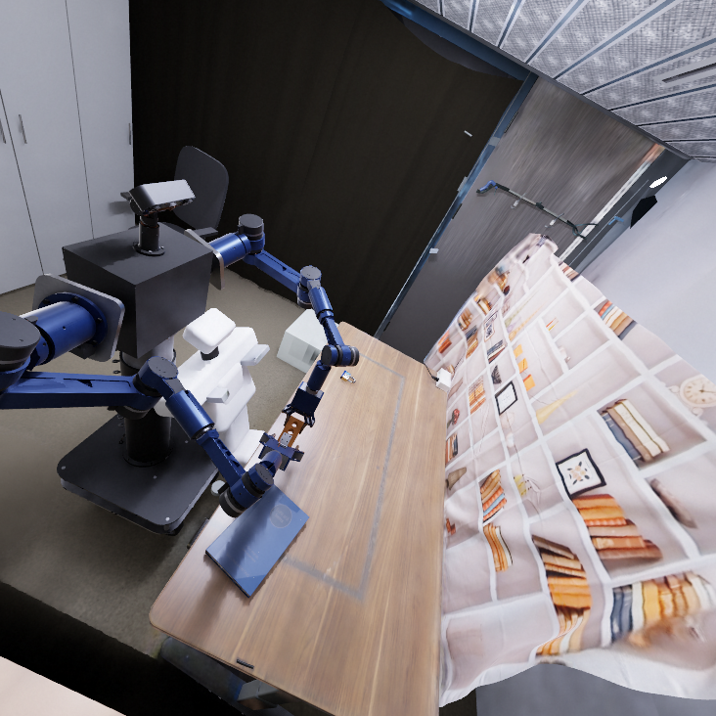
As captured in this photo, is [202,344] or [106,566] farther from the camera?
[106,566]

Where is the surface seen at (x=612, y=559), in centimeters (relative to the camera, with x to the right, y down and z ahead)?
(52.3, 41.2, 65.2)

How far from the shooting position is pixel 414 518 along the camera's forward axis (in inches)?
44.84

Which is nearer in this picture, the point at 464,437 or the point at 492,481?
the point at 492,481

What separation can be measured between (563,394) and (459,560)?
628 mm

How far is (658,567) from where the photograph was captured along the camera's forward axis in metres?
0.583

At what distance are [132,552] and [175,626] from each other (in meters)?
0.984

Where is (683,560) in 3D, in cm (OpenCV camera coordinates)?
(56.9, 35.4, 55.7)

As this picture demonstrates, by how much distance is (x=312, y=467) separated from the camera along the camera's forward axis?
3.665 ft

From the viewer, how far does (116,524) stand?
1.460 meters

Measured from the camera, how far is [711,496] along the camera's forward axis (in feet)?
1.843

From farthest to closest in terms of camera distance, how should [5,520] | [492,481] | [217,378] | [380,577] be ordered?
1. [5,520]
2. [217,378]
3. [492,481]
4. [380,577]

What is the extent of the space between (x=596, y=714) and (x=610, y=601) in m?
1.018

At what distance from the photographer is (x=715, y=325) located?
1.408 meters

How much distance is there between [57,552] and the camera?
1318 millimetres

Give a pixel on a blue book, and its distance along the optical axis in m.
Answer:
(274, 534), 0.894 m

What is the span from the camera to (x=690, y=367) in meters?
0.675

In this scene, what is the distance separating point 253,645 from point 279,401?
66.31 inches
